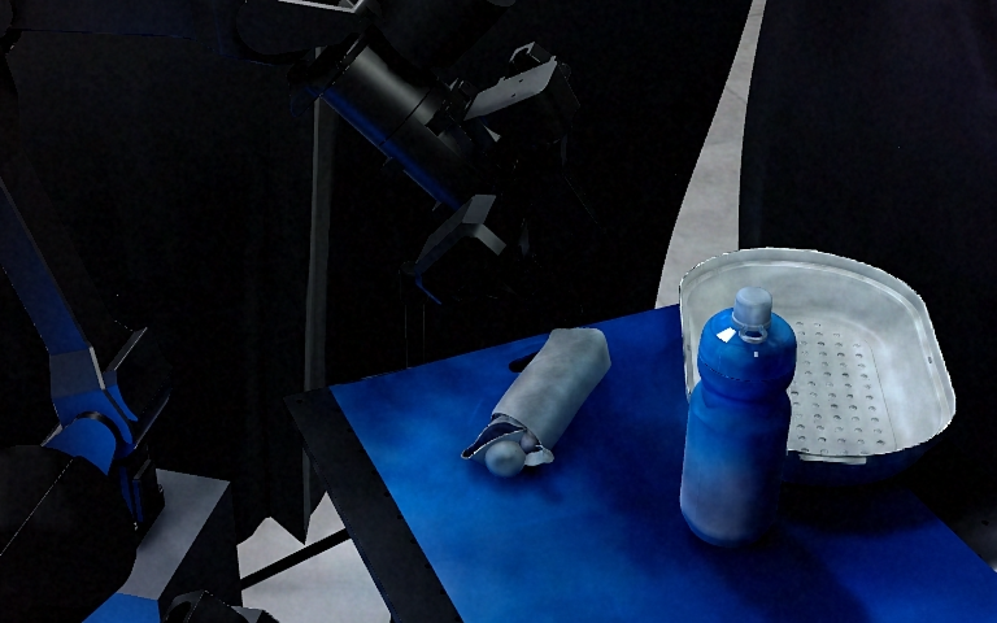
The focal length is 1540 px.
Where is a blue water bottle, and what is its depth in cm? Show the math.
Pixel: (738, 508)
Opposite edges: (685, 447), (783, 459)
Span in pixels = sqrt((783 - 685)**2 + (459 - 447)**2) = 99 px
Actual span ~ 7.2 cm
Distance = focal length * actual span / span in pixels = 1540 * 7.2 / 99 = 112.0 cm
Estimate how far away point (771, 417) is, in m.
1.11
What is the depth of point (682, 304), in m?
1.38
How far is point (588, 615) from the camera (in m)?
1.11
